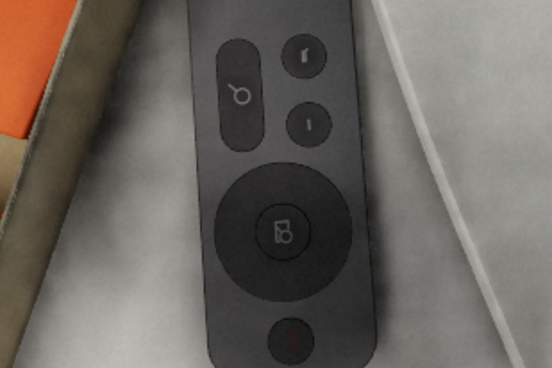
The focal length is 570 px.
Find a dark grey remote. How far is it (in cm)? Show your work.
Position in the image: (290, 142)
Endpoints: (194, 141), (362, 131)
Apparent span = √((362 - 194)² + (141 - 131)²) = 168 px
True span ≈ 4.8 cm
Depth = focal length × true span / apparent span = 570 × 4.8 / 168 = 16.3 cm
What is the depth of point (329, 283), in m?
0.160
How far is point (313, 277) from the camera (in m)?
0.160
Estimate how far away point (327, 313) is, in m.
0.160
